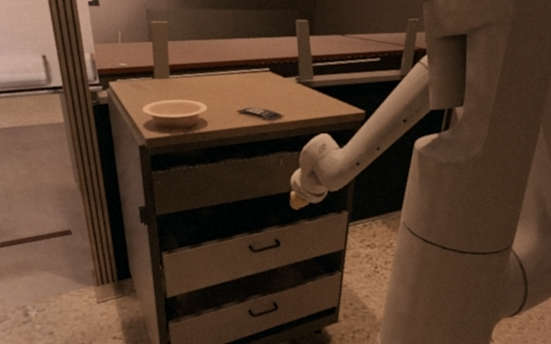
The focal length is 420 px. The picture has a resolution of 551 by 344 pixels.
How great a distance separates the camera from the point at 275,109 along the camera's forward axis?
1242 millimetres

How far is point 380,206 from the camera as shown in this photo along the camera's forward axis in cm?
244.9

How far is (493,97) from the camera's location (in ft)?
1.440

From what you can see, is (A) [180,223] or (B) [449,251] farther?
(A) [180,223]

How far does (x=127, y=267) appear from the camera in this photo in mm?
1858

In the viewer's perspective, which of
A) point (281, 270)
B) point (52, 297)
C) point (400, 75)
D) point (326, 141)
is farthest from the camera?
point (400, 75)

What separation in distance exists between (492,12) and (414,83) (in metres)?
0.427

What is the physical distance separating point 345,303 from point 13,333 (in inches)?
50.97

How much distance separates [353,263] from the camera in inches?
80.90

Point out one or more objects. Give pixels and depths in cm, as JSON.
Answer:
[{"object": "bowl", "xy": [171, 111], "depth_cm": 113.1}]

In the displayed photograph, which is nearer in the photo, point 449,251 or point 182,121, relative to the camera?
point 449,251

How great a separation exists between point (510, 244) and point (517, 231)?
0.370 feet

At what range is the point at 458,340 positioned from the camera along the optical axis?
1.802 feet

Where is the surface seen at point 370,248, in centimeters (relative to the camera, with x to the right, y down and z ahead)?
(48.8, 39.5, 217.6)

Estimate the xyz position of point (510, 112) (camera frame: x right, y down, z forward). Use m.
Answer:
(0.244, -0.062, 0.440)

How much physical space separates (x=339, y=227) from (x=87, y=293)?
3.742ft

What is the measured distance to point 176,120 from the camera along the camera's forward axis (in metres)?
1.030

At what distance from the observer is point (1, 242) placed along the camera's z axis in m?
2.129
